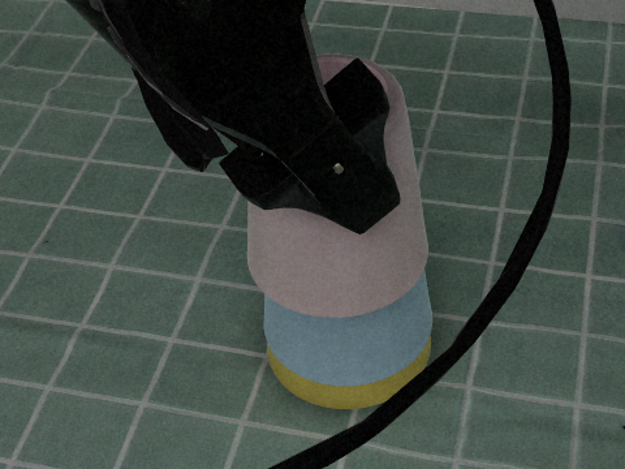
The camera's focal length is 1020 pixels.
The estimated depth of the spot at (x=508, y=76) from the camera is 24.1 inches.
The distance of the spot at (x=21, y=61) from the spot at (x=51, y=140) is about 3.5 inches.
Along the camera's viewing axis, the spot at (x=130, y=467) is 17.2 inches out.
Measured from the camera, the spot at (x=159, y=156) is 23.0 inches away.
In camera coordinates, the spot at (x=21, y=61) has a depth of 26.0 inches.
The distance from the camera to the spot at (x=323, y=454) comes out to 8.4 inches.
The photo places the spot at (x=51, y=140) at a depth of 23.6 inches.
